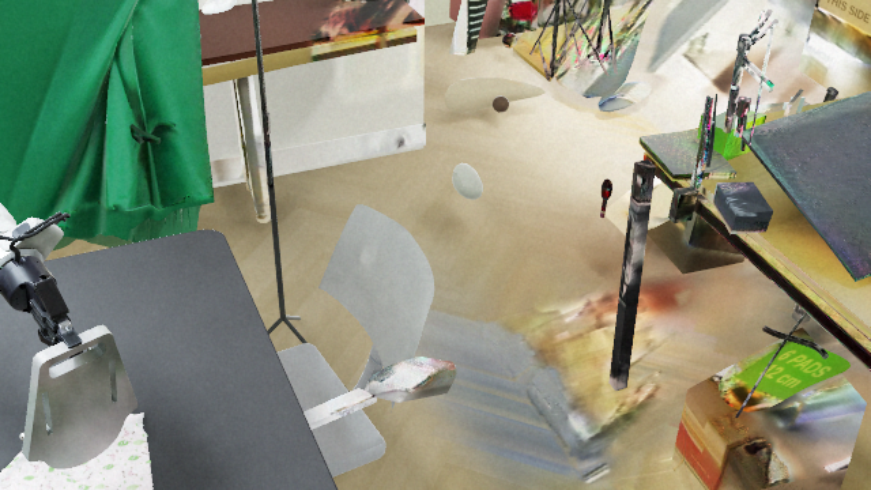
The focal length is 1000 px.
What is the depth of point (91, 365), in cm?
150.9
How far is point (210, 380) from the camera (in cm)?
193.9
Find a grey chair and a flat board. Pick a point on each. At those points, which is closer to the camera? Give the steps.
Grey chair: pixel (376, 271), depth ≈ 233.2 cm
Flat board: pixel (72, 398), depth ≈ 152.3 cm
Comparison: 152.3 < 233.2
Closer: flat board
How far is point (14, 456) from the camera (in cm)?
176.6
